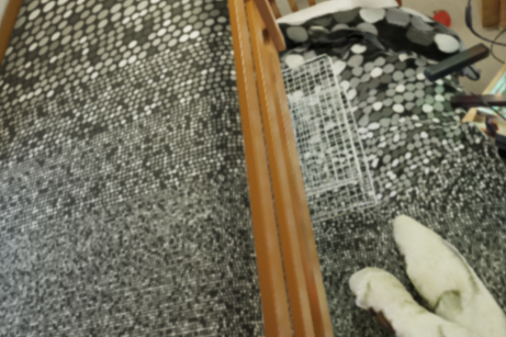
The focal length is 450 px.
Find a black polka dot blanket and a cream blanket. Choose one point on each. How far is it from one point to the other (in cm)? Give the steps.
Black polka dot blanket: pixel (388, 33), depth ≈ 203.6 cm
Cream blanket: pixel (464, 321), depth ≈ 129.4 cm
Difference in the image plane ≈ 103.5 cm
Depth difference = 203.6 - 129.4 = 74.2 cm
Total distance = √(difference in the image plane² + depth difference²) = √(103.5² + 74.2²) = 127.3 cm
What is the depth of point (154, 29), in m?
1.305
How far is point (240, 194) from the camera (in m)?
0.893
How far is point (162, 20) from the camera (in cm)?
131.0
